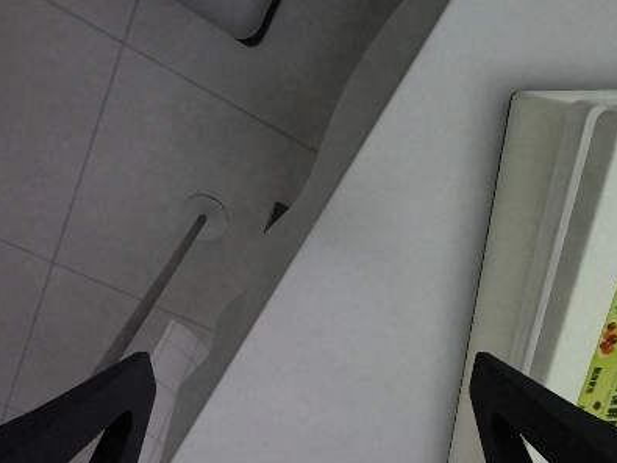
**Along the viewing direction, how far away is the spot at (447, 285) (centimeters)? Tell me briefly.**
Maybe 29.2 centimetres.

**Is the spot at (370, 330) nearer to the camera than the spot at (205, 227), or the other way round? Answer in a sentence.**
The spot at (370, 330) is closer.

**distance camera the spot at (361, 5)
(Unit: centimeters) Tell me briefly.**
Roughly 88.1 centimetres.

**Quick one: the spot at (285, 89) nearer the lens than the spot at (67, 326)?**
Yes.

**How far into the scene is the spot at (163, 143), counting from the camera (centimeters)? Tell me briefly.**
Close to 100.7 centimetres.

